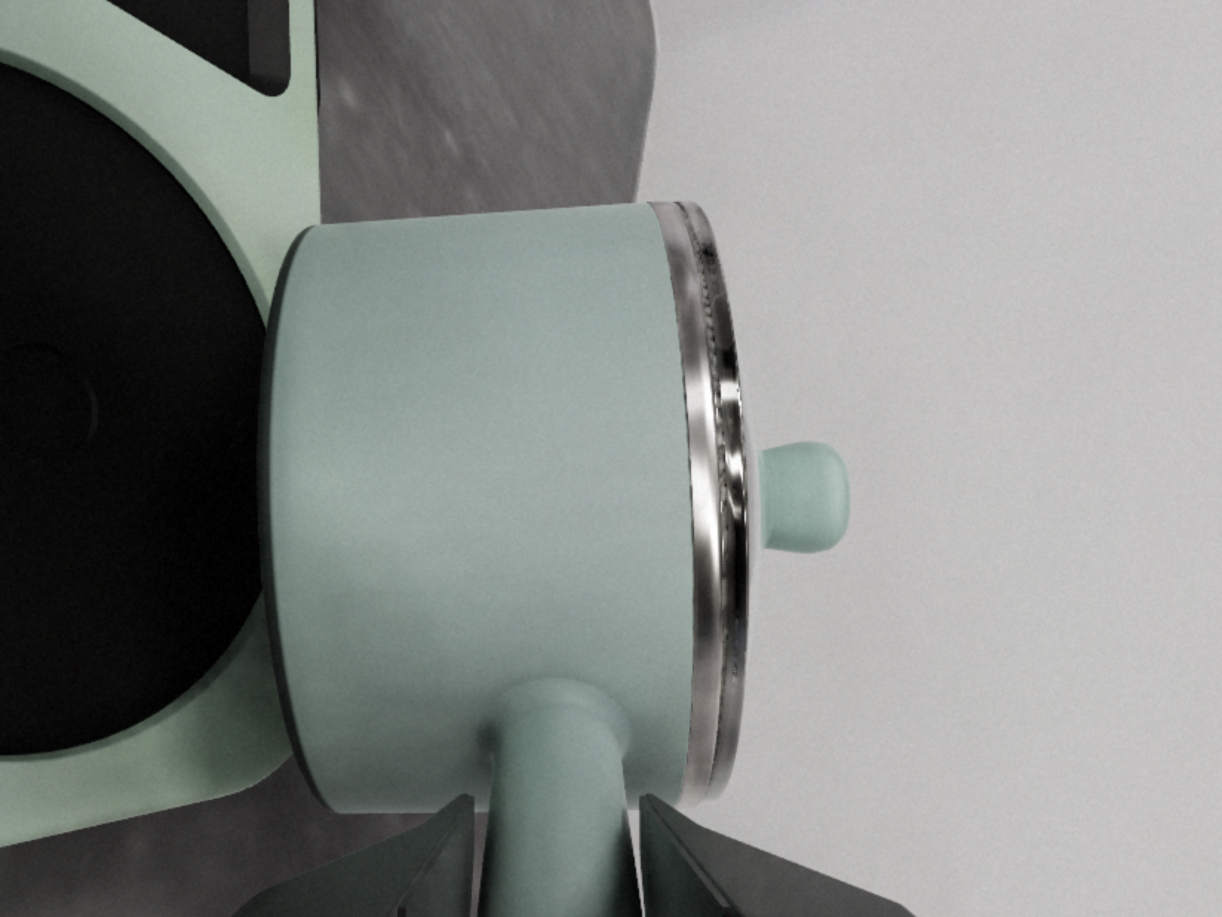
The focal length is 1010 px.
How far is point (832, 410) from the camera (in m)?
0.562
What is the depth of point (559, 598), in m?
0.197
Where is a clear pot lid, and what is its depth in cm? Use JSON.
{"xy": [783, 480], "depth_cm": 26.0}
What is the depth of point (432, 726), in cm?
20.9
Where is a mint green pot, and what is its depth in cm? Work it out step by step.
Location: (410, 393)
Opposite edges: (262, 582), (722, 562)
Apparent size = √((722 - 262)² + (582 - 562)²) = 460 px
True size ≈ 9.0 cm
Depth = focal length × true size / apparent size = 1010 × 9.0 / 460 = 19.8 cm
